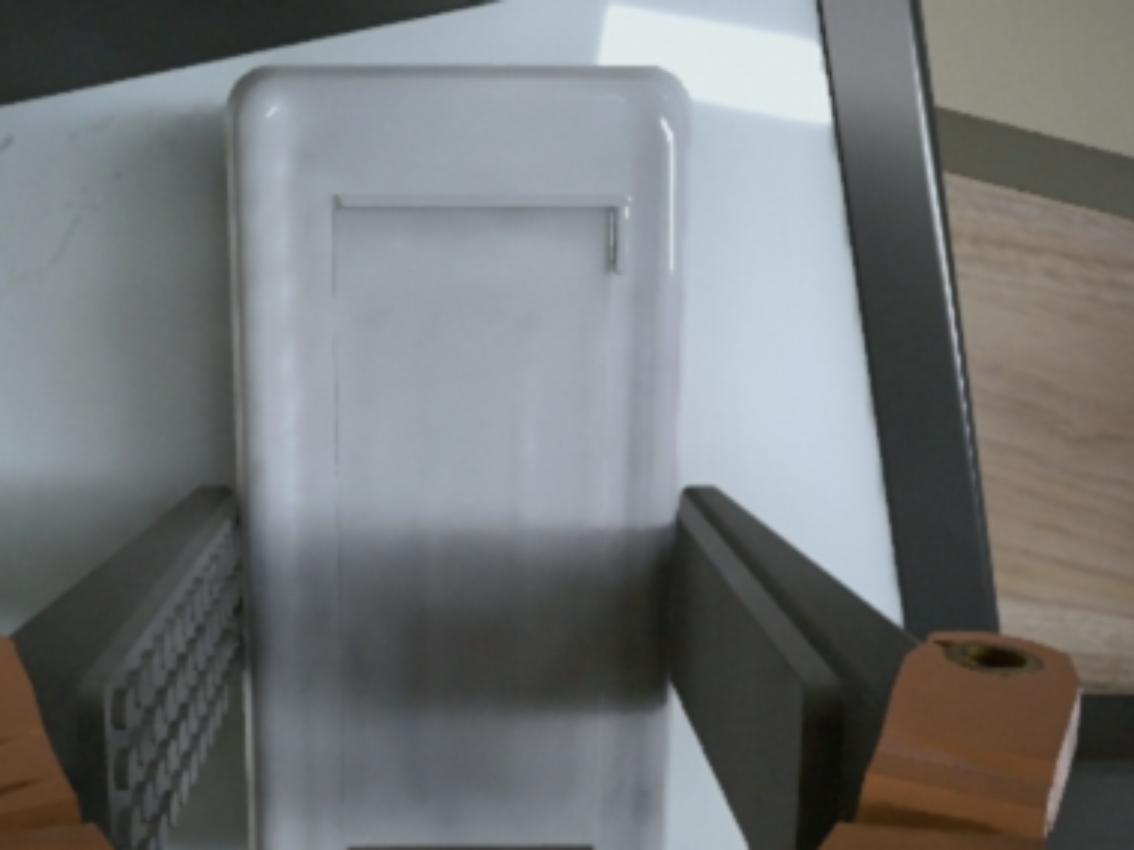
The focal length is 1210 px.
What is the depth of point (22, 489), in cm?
18.0
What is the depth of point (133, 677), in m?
0.09
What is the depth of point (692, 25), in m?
0.17
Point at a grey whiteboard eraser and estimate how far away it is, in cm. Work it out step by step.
Position in the image: (402, 438)
Edges: (236, 463), (682, 463)
Apparent span = 682 − 236 = 446 px
Physical span ≈ 4.9 cm
Depth = focal length × physical span ÷ apparent span = 1210 × 4.9 ÷ 446 = 13.3 cm
